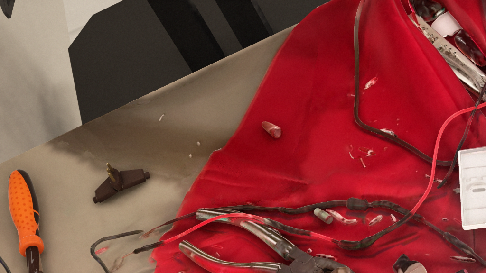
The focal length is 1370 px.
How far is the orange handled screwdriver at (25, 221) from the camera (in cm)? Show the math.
Real span ≈ 2.7 cm
Edges: (14, 223), (39, 219)
Span in the image = √((39 − 14)² + (223 − 219)²) = 25 px
Depth = focal length × real span / span in the image = 1370 × 2.7 / 25 = 148.0 cm
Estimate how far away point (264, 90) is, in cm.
149.5
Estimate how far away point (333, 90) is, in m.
1.453
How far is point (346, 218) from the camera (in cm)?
133.7
